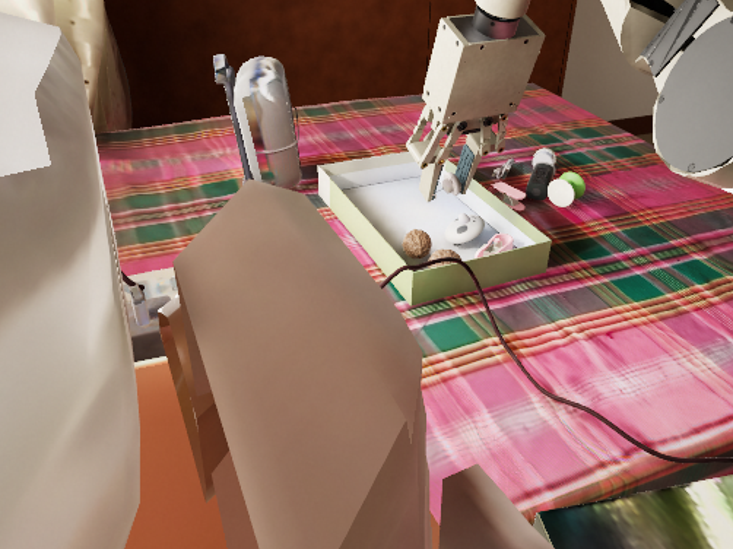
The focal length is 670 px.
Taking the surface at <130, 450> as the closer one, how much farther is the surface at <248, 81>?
0.60 m

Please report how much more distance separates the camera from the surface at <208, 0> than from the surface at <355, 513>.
1.56 m

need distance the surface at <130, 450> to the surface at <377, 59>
1.85 m

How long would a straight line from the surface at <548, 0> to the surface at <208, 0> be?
1.01 m

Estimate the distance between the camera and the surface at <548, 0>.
1.96 m

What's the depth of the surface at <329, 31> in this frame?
1.77 m

